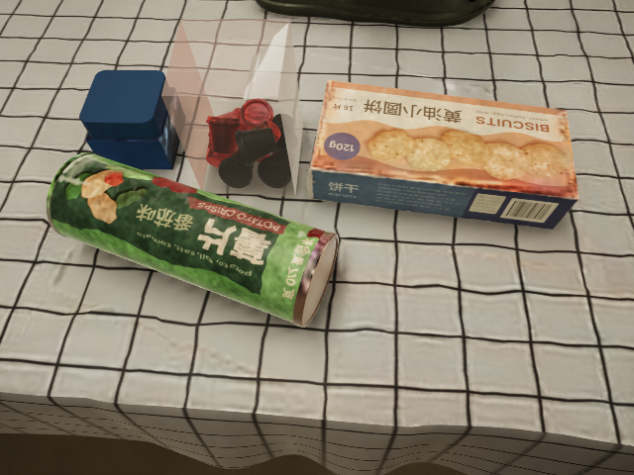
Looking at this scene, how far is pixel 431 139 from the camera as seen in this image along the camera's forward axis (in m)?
0.38

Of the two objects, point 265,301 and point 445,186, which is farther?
point 445,186

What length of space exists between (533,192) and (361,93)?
0.15m

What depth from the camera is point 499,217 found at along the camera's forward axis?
381 mm

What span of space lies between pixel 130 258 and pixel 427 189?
0.22 meters

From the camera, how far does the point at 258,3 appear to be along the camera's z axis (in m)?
0.52

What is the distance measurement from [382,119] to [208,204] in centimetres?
15.5

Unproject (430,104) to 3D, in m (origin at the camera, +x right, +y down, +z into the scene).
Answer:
(0.091, -0.107, 0.394)

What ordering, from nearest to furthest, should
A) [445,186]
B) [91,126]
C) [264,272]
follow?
[264,272]
[445,186]
[91,126]

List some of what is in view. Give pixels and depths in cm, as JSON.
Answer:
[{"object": "clear plastic box", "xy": [226, 123], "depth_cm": 33.6}, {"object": "green chips can", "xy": [279, 252], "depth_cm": 30.5}]

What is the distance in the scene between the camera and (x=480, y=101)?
39.6cm

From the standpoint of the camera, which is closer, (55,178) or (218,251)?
(218,251)

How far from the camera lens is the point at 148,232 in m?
0.32

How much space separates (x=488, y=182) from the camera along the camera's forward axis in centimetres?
35.5

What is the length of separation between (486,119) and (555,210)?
0.09 metres

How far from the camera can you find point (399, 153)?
37.0 centimetres

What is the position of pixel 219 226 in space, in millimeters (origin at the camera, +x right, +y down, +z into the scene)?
(-63, -7, 316)

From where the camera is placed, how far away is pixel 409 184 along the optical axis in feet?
1.19
